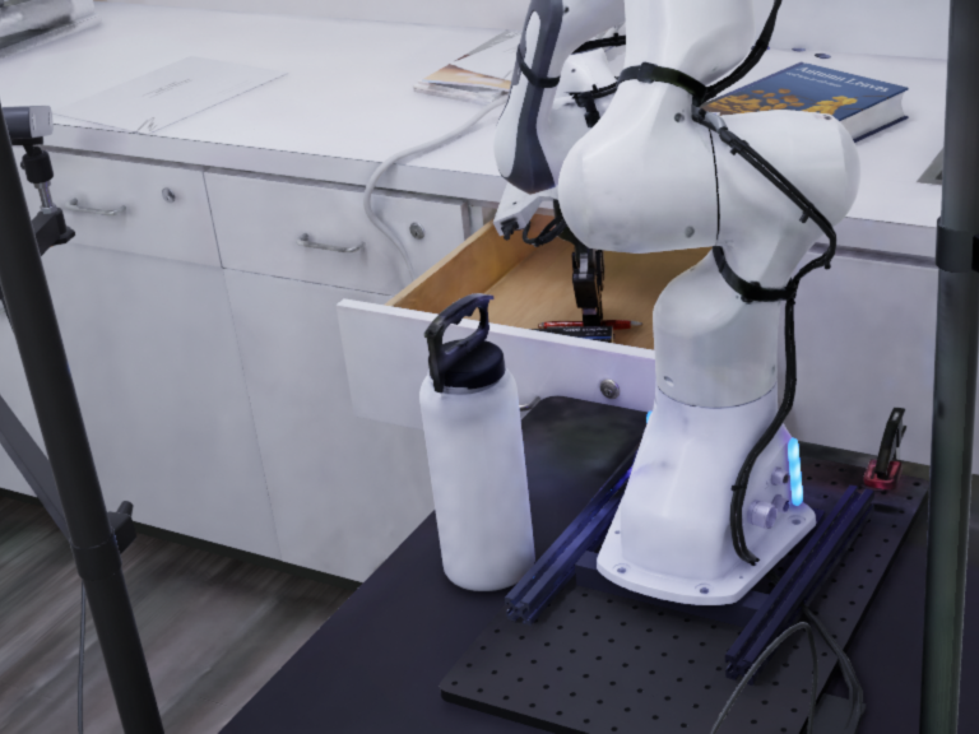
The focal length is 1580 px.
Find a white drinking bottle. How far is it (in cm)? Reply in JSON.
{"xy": [460, 470], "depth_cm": 142.8}
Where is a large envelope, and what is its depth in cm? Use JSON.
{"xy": [191, 84], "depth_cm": 255.8}
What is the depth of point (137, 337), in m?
2.607
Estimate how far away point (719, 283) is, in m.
1.369
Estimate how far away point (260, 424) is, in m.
2.556
